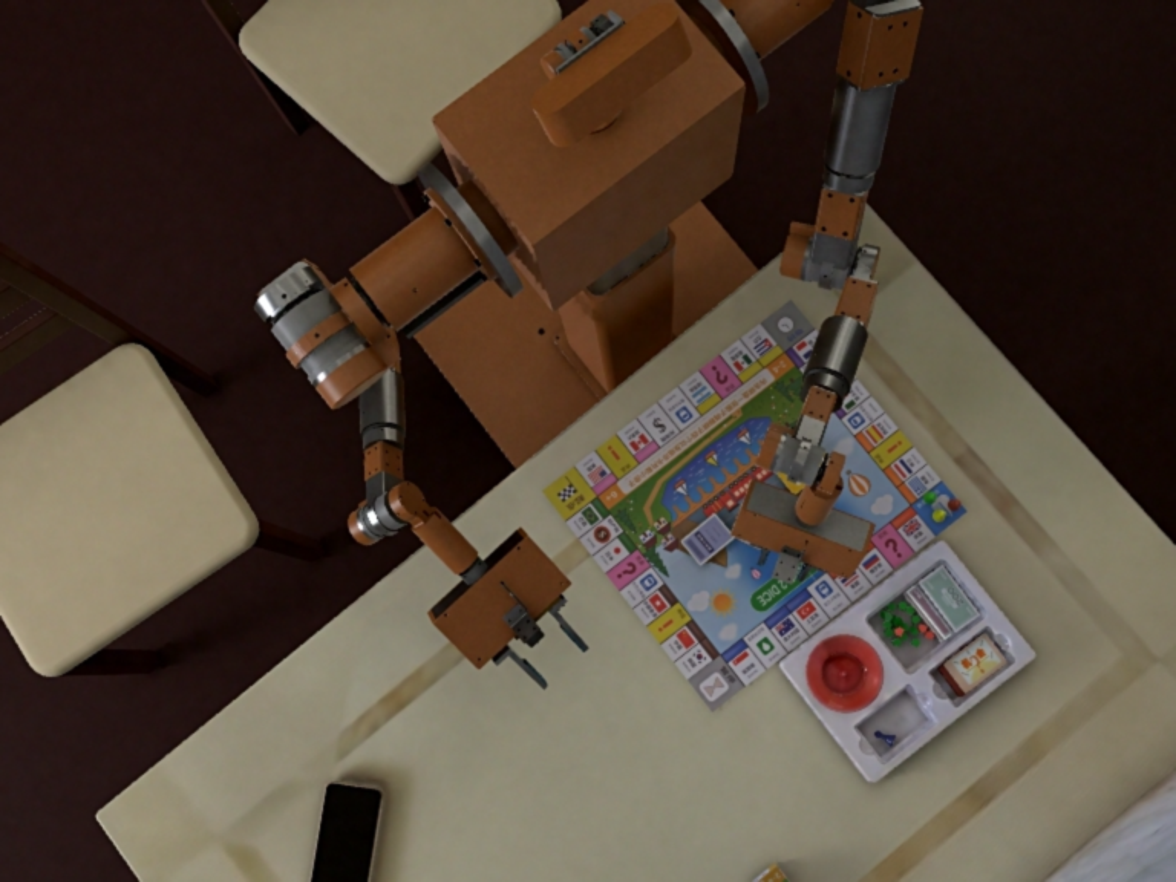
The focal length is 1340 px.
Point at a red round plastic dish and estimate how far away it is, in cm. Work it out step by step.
Pixel: (852, 680)
Edges: (844, 633), (844, 713)
Apparent span = 713 - 633 = 80 px
True span ≈ 10.3 cm
Distance = focal length × true span / apparent span = 1340 × 10.3 / 80 = 172.5 cm
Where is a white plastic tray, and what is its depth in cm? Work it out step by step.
Pixel: (916, 715)
Edges: (823, 725), (989, 596)
Apparent span = √((989 - 823)² + (725 - 596)²) = 210 px
True span ≈ 27.7 cm
Distance = focal length × true span / apparent span = 1340 × 27.7 / 210 = 176.8 cm
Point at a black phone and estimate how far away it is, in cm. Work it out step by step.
Pixel: (340, 821)
Edges: (318, 830), (376, 839)
Apparent span = √((376 - 318)² + (839 - 830)²) = 59 px
True span ≈ 7.9 cm
Distance = focal length × true span / apparent span = 1340 × 7.9 / 59 = 179.4 cm
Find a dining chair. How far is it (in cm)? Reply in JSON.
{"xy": [120, 469], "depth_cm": 218.7}
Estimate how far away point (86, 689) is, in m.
2.59
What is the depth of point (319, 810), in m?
1.79
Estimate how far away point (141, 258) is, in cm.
273.2
